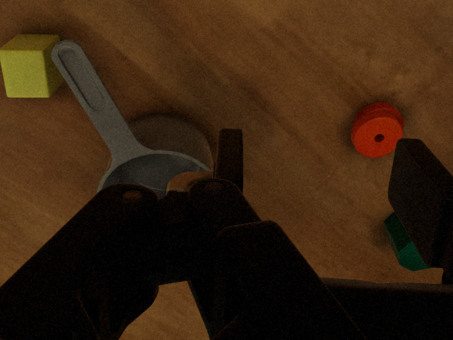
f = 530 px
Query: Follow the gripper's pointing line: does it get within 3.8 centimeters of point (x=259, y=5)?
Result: Yes.
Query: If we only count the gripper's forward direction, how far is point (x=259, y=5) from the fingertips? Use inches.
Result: About 8.1 inches.
